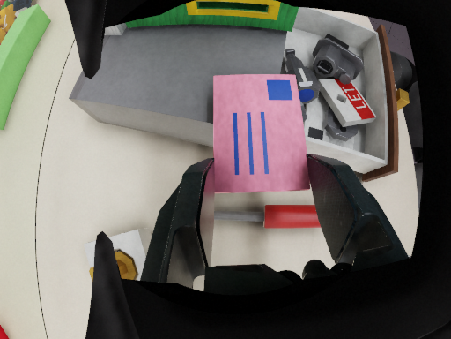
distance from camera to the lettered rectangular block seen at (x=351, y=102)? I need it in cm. 16.4 cm.
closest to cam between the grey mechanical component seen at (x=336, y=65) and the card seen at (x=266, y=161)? The card.
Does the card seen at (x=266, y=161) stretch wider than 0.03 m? Yes.
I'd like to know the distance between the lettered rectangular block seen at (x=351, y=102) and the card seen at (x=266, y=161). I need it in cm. 11.1 cm.
